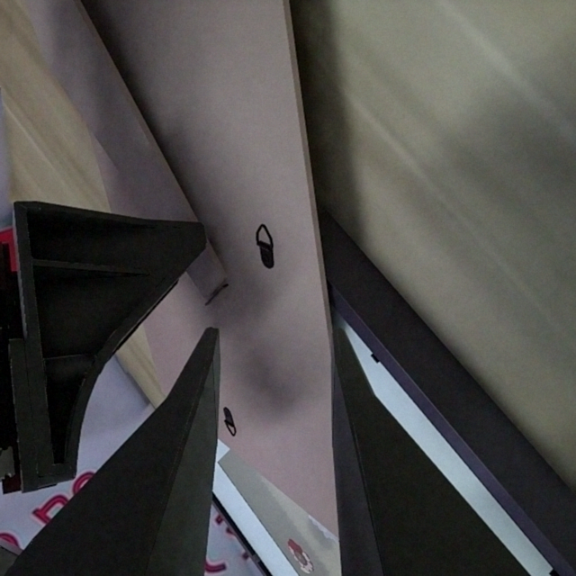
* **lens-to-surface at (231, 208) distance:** 25.0 cm
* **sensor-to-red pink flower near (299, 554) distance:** 38.6 cm
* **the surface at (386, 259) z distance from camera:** 22.9 cm
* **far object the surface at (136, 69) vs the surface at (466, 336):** The surface at (136, 69)
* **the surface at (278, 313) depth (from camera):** 25.2 cm
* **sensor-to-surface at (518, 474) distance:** 20.7 cm
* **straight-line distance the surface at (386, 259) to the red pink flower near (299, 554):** 24.9 cm
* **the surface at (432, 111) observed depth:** 18.4 cm
